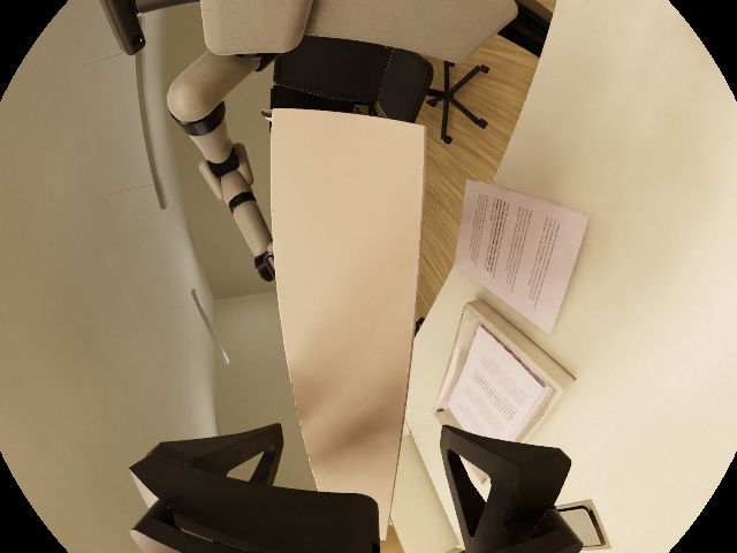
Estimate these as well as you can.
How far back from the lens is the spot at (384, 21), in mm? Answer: 268 mm
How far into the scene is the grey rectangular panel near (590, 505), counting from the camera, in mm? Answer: 276 mm
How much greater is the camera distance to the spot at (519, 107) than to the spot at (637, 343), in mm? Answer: 914 mm
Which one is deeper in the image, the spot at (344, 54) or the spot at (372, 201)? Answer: The spot at (344, 54)
